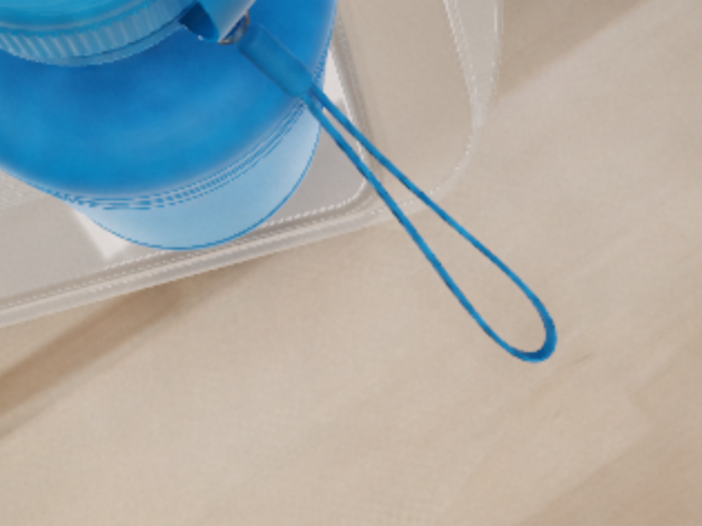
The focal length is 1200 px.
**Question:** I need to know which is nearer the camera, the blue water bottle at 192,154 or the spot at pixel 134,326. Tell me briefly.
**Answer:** The blue water bottle at 192,154 is in front.

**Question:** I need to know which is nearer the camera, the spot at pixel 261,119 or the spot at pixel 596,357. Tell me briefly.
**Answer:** The spot at pixel 261,119 is in front.

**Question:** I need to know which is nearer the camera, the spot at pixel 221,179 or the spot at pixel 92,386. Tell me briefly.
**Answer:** The spot at pixel 221,179 is in front.

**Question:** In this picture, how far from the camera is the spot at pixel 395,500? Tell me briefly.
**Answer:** Estimated at 31.7 centimetres.

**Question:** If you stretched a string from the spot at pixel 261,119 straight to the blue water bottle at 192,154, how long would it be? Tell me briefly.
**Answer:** ~1.2 centimetres

